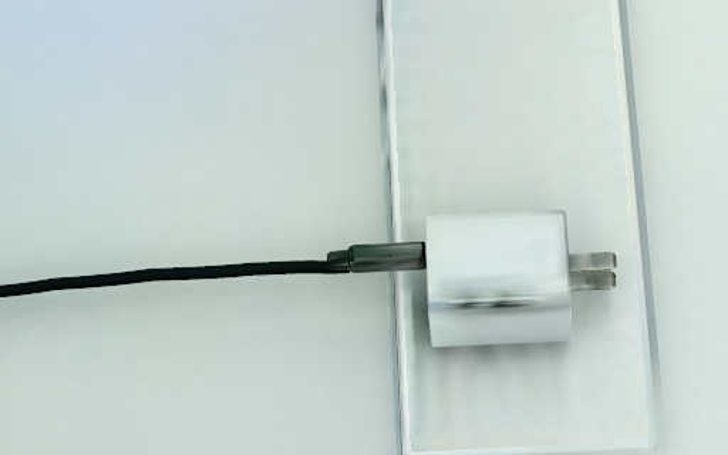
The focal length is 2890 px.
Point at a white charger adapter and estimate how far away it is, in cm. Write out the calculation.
Position in the image: (475, 296)
Endpoints: (518, 212), (524, 342)
Size in pixels = √((524 − 518)² + (342 − 212)²) = 130 px
Actual size ≈ 4.3 cm
Distance from the camera = focal length × actual size ÷ size in pixels = 2890 × 4.3 ÷ 130 = 95.6 cm
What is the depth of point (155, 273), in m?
0.95
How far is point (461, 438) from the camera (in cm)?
93.6
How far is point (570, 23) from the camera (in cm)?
101.3
